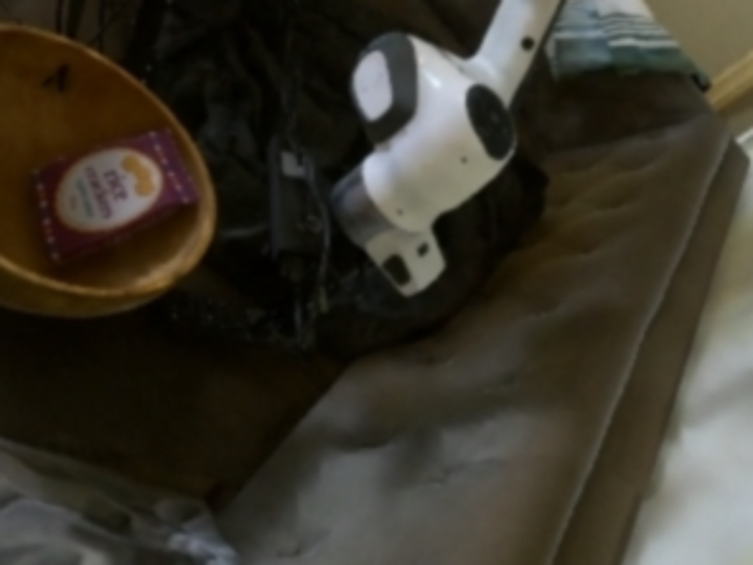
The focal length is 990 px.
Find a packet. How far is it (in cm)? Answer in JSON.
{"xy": [103, 179], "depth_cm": 93.5}
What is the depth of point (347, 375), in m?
1.15
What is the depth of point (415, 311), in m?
1.16
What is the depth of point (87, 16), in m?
1.15
